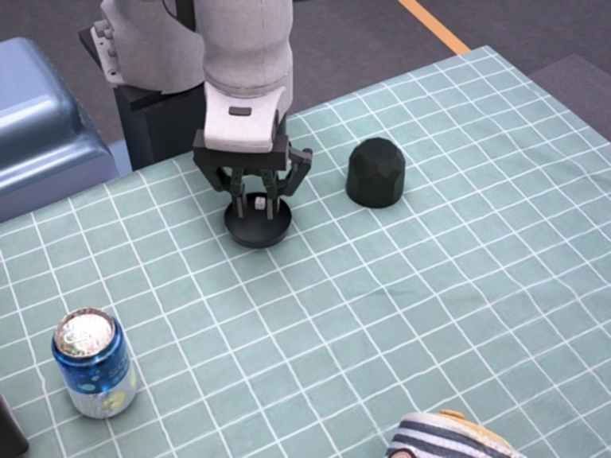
* **camera depth of the surface at (295, 293) (millimetres):** 833
* **camera depth of the black dice cup at (379, 157) (millimetres):** 887
* **camera depth of the surface at (547, 192) (millimetres):** 944
* **camera depth of the surface at (39, 242) (millimetres):** 873
* **camera depth of the surface at (573, 205) (millimetres):** 929
